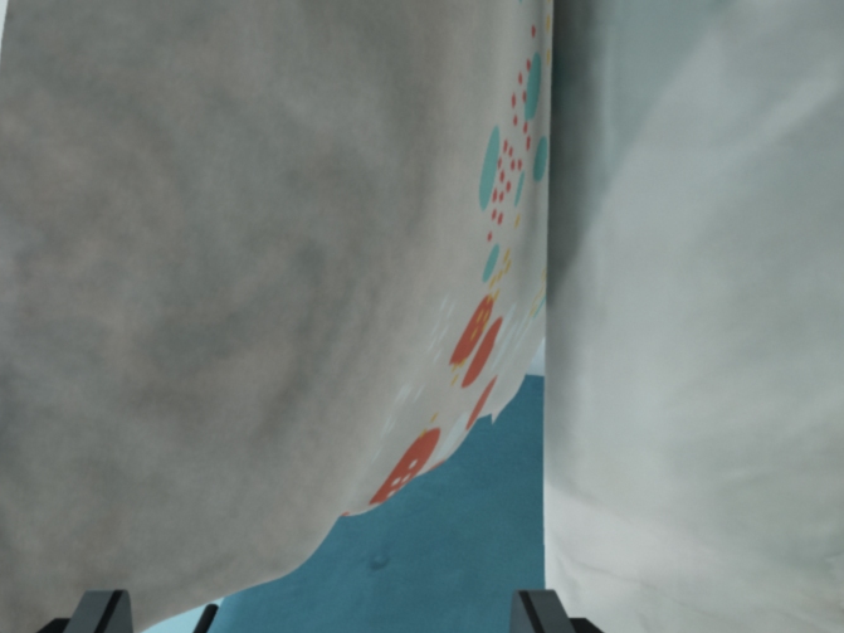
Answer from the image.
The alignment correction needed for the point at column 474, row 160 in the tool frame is 40 mm right and 79 mm up.
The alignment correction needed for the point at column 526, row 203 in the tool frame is 80 mm right and 57 mm up.
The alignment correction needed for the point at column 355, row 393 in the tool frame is 8 mm right and 21 mm up.
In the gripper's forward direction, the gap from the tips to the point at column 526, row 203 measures 214 mm.
